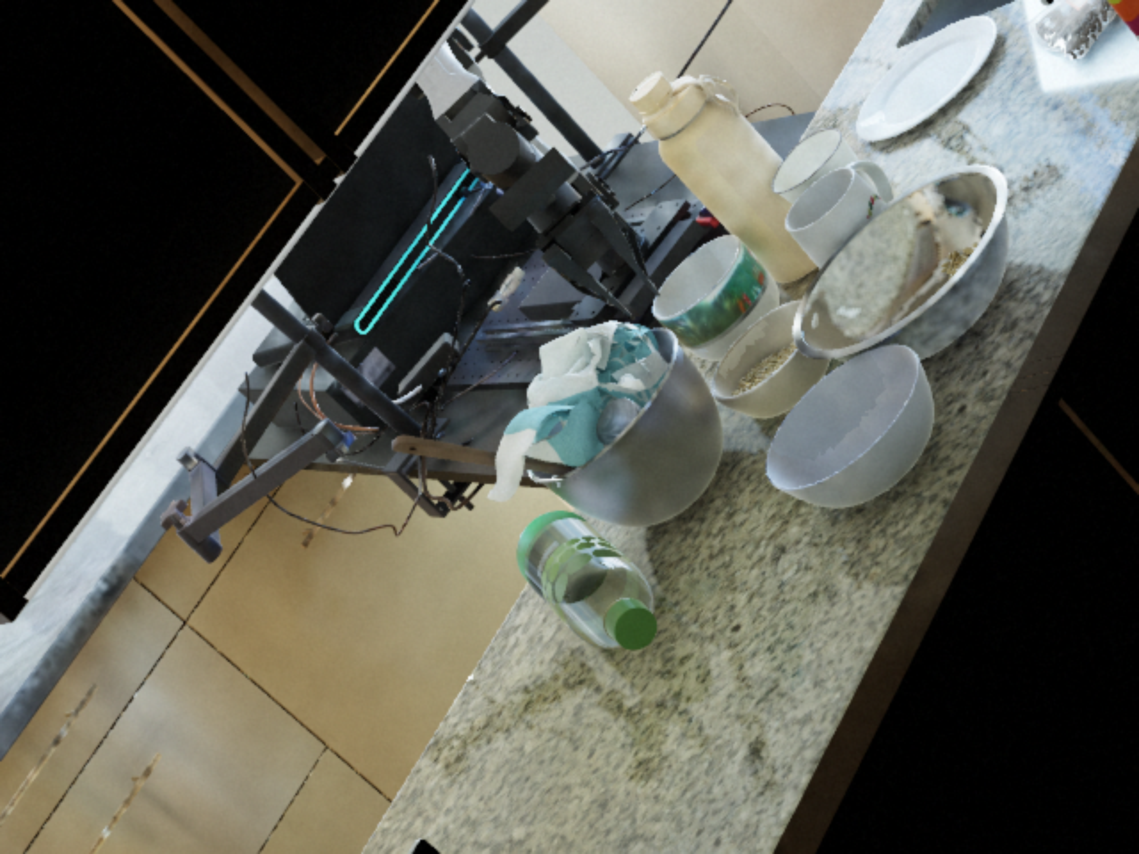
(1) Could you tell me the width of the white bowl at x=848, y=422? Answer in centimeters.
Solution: around 15 cm
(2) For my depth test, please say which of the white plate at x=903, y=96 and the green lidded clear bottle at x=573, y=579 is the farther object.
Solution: the white plate
